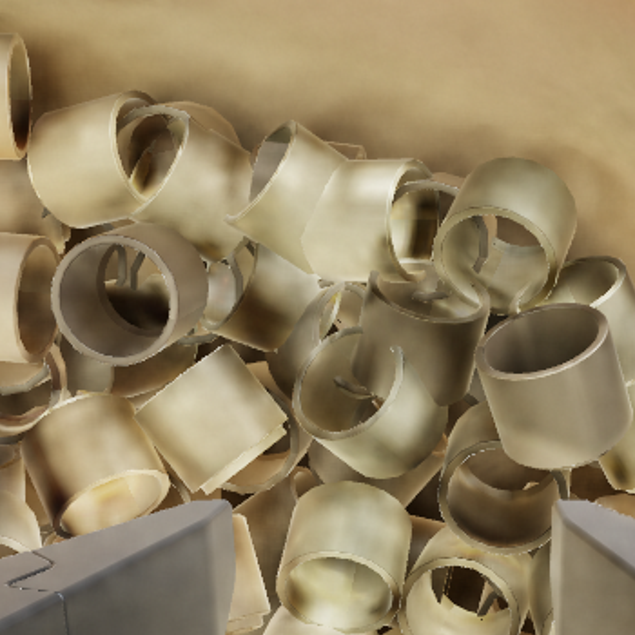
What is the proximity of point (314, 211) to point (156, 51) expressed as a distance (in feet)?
0.192

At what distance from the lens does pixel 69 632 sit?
0.115m

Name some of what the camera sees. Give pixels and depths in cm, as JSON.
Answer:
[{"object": "small sleeve", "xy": [534, 394], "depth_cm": 25.8}]

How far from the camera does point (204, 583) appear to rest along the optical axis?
0.490 feet

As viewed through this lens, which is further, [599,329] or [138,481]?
[138,481]

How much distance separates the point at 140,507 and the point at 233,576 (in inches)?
6.13

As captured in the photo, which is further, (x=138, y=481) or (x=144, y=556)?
(x=138, y=481)

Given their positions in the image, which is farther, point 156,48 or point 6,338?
point 156,48

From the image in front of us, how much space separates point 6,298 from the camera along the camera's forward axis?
0.289m

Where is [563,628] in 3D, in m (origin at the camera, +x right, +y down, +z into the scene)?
(0.026, 0.033, 0.149)

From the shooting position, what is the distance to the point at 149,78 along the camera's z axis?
0.331 metres

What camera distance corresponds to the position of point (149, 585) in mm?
133

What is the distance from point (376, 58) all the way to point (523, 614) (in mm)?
122

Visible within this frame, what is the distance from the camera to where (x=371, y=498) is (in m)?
0.301

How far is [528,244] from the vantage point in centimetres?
32.4

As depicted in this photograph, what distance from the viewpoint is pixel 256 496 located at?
1.086 feet

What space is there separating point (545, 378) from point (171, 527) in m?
0.124

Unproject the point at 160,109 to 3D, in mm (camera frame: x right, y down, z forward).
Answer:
(-33, -44, 311)
